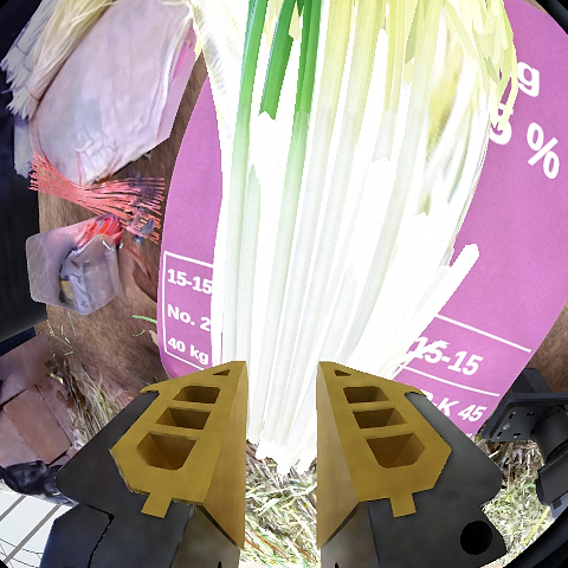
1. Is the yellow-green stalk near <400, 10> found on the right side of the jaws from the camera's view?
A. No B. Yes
B.
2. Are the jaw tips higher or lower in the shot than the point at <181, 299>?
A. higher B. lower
B.
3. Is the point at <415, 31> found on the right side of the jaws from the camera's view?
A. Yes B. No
A.
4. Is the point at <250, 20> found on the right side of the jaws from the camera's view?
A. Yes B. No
B.
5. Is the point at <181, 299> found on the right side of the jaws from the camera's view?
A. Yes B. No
B.
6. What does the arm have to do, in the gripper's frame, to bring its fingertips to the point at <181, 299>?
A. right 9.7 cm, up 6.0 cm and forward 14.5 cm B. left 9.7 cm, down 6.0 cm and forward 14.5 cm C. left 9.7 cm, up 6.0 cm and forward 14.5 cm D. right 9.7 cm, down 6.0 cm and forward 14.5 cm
B.
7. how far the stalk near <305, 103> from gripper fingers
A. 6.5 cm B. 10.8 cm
B.
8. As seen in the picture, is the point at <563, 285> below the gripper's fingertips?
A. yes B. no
B.
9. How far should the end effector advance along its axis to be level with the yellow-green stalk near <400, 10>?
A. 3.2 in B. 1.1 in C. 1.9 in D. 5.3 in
C.
